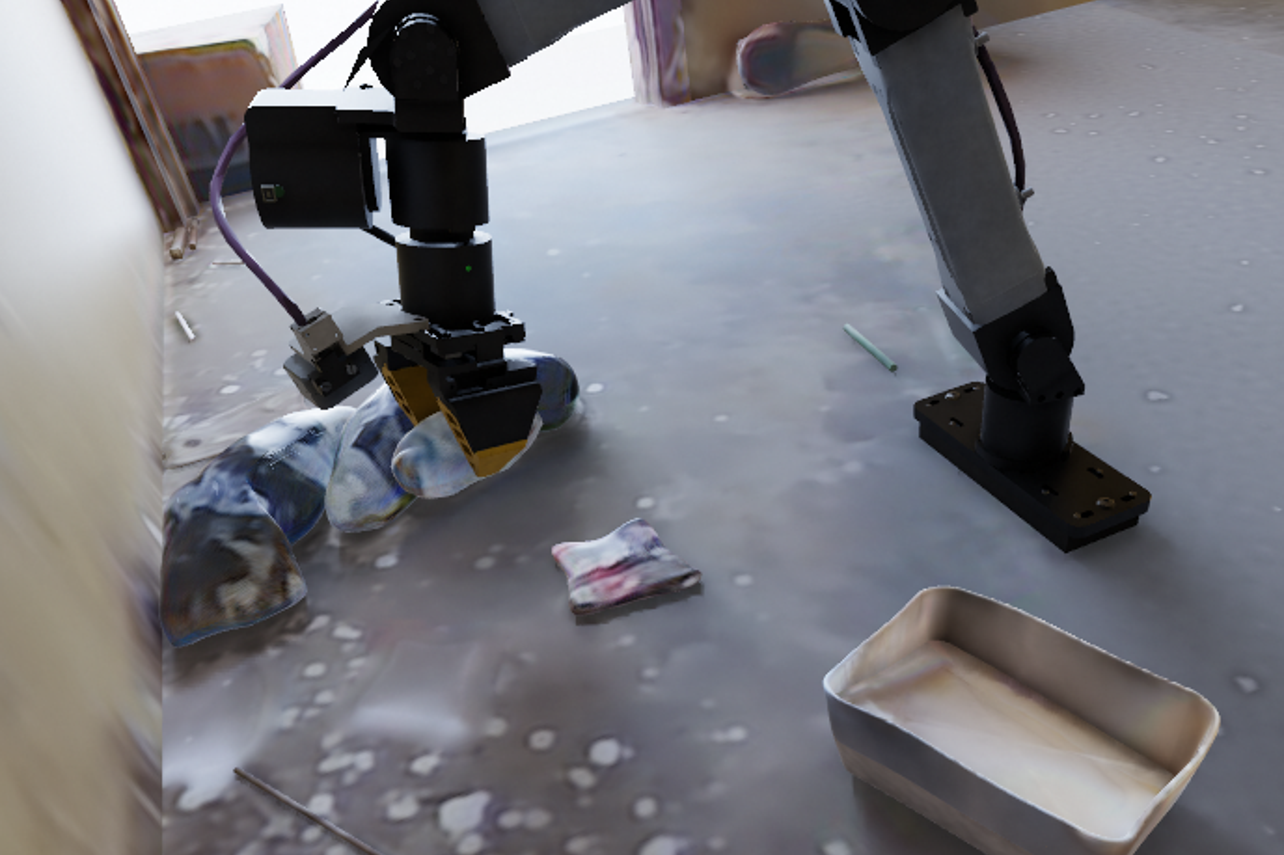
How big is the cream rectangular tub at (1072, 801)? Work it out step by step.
Physical size ≈ 17.1 cm
Edge pixels: (867, 639), (1162, 815)
Apparent size = √((1162 - 867)² + (815 - 639)²) = 344 px
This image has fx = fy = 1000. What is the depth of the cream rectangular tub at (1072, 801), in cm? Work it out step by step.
Distance from the camera = focal length · physical size / apparent size = 1000 · 17.1 / 344 = 49.7 cm
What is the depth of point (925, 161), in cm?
59.4
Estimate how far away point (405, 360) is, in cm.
64.9
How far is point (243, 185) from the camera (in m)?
1.662
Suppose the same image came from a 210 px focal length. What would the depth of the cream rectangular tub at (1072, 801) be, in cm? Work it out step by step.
Distance from the camera = focal length · physical size / apparent size = 210 · 17.1 / 344 = 10.4 cm
